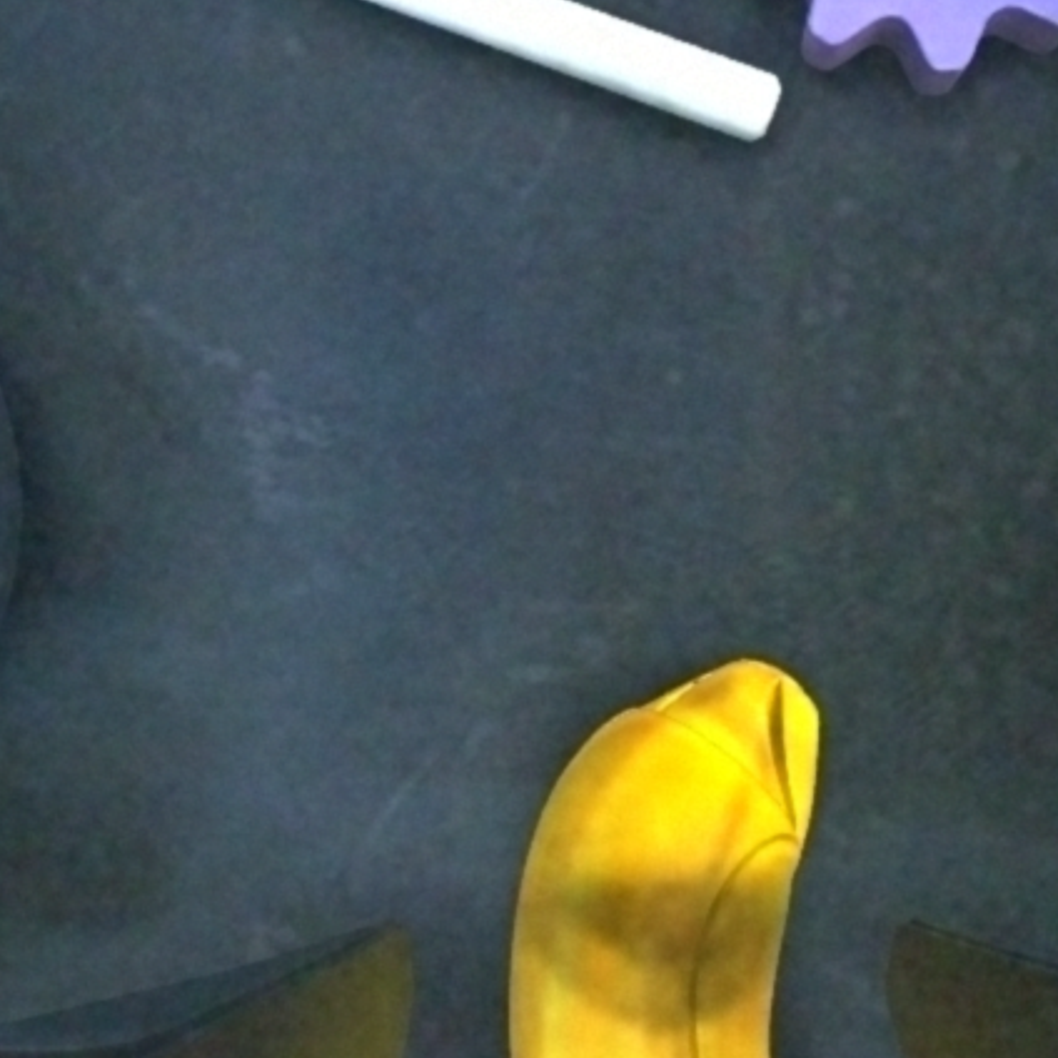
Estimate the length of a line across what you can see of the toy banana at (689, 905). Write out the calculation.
Real size ~ 3.2 cm
Edge pixels: (519, 893), (785, 913)
Apparent size = sqrt((785 - 519)**2 + (913 - 893)**2) = 267 px
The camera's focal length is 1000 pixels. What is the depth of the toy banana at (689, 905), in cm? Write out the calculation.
Depth = focal length * real size / apparent size = 1000 * 3.2 / 267 = 12.0 cm
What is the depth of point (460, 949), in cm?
14.9
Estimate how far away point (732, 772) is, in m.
0.116
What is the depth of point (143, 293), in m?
0.150
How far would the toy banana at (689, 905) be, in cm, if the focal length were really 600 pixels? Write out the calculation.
Depth = focal length * real size / apparent size = 600 * 3.2 / 267 = 7.2 cm
